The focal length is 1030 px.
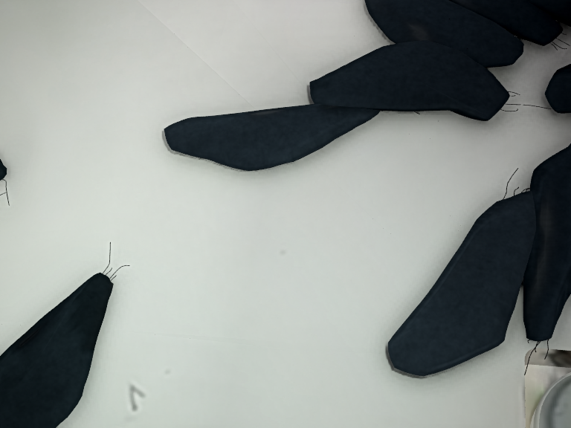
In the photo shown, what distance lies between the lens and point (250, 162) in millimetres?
328

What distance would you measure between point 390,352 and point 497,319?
0.032 meters

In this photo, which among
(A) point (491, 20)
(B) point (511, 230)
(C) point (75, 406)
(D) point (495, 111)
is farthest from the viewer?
(A) point (491, 20)

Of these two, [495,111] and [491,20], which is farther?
[491,20]

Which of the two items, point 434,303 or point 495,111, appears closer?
point 434,303

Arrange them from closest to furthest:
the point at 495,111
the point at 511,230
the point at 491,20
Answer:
the point at 511,230 < the point at 495,111 < the point at 491,20

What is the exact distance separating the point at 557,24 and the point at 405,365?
0.457ft

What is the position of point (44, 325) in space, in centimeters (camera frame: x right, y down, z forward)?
(-7.0, 3.3, 29.9)

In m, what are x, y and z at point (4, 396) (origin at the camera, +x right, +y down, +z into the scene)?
(-0.079, 0.051, 0.287)

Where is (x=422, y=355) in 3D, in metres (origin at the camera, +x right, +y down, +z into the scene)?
(0.039, 0.040, 0.290)

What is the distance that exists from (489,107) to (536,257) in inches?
2.19

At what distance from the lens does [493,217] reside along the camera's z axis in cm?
31.3

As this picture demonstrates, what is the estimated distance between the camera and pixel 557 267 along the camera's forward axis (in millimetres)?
304

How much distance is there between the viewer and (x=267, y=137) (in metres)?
0.332

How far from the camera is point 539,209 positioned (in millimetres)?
314

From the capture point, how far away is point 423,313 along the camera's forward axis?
296mm

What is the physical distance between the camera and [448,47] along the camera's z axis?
34.6 centimetres

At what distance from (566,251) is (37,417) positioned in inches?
6.33

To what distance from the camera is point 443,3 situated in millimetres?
357

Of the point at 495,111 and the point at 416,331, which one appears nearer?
the point at 416,331

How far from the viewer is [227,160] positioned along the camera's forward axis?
330mm

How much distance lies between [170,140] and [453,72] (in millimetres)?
96
